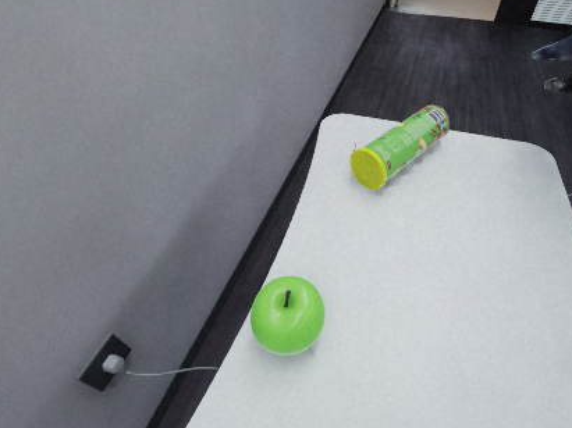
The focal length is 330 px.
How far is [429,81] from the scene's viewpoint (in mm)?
2093

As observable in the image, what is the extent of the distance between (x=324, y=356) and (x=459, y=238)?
26.0 centimetres

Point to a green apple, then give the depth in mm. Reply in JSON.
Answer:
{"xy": [288, 314], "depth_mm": 330}

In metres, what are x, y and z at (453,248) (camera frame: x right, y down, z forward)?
(0.243, 0.049, 0.439)

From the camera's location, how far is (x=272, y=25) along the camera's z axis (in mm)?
1039

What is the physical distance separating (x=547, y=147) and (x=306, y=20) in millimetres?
1410

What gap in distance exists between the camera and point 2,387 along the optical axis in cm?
54.5

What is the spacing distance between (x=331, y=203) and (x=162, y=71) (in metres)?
0.425

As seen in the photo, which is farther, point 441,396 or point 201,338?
point 201,338

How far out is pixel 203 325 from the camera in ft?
3.467

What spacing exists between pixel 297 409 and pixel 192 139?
639 mm

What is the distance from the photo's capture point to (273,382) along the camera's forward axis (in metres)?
0.356

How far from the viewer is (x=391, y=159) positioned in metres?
0.493

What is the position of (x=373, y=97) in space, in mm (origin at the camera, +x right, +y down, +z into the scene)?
(561, -732, 1986)

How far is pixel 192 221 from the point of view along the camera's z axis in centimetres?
88.4

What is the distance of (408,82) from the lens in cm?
209.4

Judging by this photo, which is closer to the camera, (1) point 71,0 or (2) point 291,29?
(1) point 71,0

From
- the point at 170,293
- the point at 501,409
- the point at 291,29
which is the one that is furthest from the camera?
the point at 291,29
